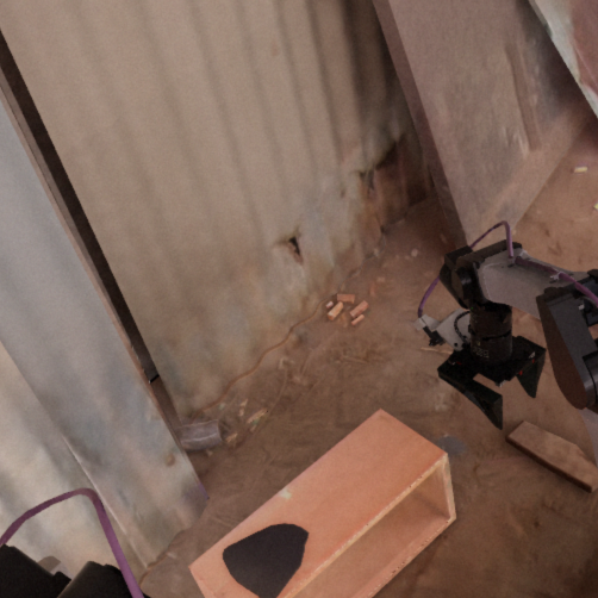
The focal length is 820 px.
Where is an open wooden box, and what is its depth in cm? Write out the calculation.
Pixel: (374, 496)
Endpoints: (286, 486), (379, 590)
Apparent size = √((379 - 286)² + (590 - 486)²) = 140 px
Real size ≈ 19.8 cm
Distance = focal length × real size / apparent size = 820 × 19.8 / 140 = 116.0 cm
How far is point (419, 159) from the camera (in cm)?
172.7
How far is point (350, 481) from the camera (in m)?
1.100
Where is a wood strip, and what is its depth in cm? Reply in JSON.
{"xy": [568, 461], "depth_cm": 121.5}
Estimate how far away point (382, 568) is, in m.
1.154
